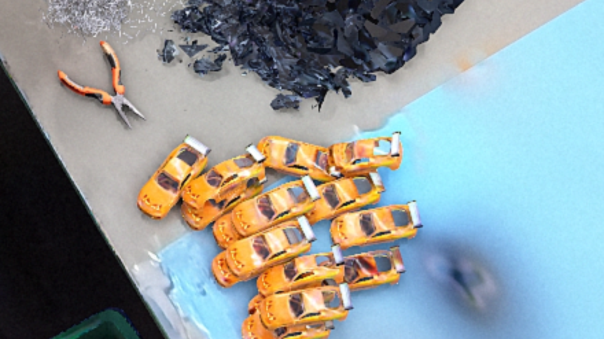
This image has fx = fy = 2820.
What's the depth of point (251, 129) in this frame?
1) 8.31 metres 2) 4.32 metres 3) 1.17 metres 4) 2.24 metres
2) 4.32 metres
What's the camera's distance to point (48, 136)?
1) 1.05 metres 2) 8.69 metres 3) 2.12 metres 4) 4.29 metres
4) 4.29 metres
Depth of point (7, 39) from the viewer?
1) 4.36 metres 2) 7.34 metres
1) 4.36 metres
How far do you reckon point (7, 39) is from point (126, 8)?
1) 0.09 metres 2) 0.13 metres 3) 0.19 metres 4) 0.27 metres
3) 0.19 metres
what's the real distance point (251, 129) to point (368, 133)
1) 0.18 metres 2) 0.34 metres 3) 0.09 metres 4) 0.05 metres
1) 0.18 metres
